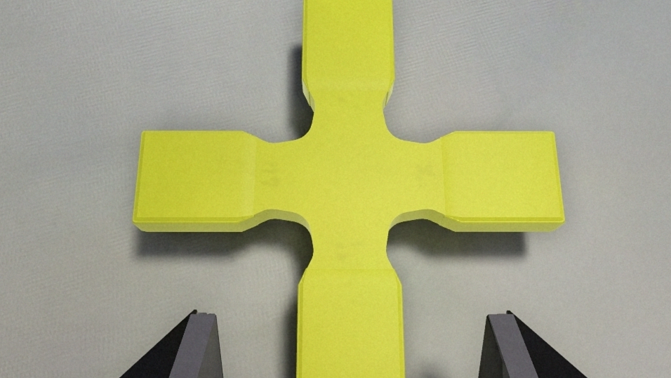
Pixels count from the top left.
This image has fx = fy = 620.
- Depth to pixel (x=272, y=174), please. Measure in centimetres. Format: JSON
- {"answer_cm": 18.8}
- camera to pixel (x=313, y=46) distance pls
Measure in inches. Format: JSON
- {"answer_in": 7.9}
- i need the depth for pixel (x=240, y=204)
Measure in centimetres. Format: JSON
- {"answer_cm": 18.4}
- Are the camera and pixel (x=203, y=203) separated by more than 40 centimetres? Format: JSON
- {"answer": false}
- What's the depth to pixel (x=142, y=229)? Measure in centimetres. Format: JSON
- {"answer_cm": 19.0}
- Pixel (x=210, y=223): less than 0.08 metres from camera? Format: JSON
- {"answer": false}
